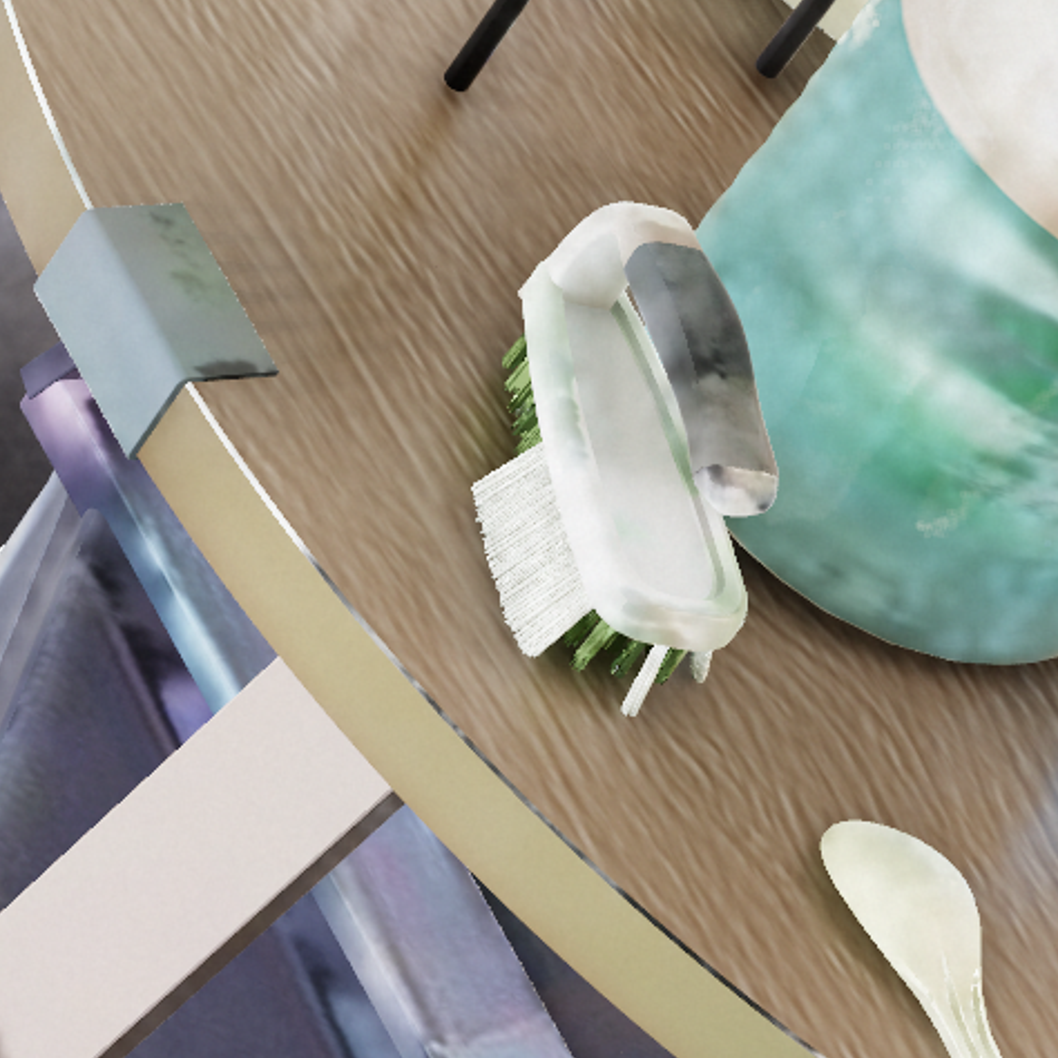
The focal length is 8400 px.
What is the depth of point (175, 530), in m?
2.450
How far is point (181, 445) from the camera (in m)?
1.842
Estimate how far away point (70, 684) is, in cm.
240.2
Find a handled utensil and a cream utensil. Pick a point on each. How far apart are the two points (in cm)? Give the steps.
Handled utensil: pixel (570, 505), depth ~ 183.2 cm
Cream utensil: pixel (896, 864), depth ~ 182.8 cm
Offset in the image plane ~ 10.6 cm
Depth offset = 183.2 - 182.8 = 0.4 cm
Distance = sqrt(offset in the image plane**2 + depth offset**2) = sqrt(10.6**2 + 0.4**2) = 10.6 cm
